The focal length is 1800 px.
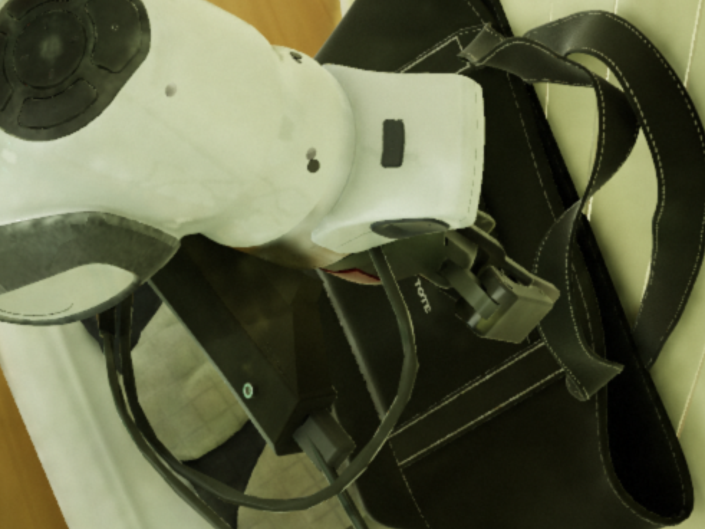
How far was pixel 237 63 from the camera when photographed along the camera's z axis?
2.277 ft

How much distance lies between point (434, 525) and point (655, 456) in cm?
23.0

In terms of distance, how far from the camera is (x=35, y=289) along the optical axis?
73.6 cm

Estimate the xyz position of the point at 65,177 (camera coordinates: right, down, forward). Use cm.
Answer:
(-10.8, -3.3, 68.4)

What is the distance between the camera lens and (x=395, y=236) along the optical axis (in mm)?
768

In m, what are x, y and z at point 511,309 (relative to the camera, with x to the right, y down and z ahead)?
(0.074, 0.021, 0.839)

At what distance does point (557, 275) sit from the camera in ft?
3.219

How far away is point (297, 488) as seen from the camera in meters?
1.525

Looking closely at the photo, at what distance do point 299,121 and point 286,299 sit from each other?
10.5 centimetres

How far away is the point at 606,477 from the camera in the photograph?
1.208 m

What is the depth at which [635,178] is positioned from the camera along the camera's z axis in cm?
110.2

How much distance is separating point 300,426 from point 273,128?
0.489 ft

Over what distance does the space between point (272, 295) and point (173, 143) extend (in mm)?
148

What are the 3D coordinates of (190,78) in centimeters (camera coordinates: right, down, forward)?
(-6.0, -6.9, 67.3)

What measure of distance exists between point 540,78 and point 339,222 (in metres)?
0.342

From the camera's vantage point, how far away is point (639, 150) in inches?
42.18

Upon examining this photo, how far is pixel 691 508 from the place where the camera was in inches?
47.93
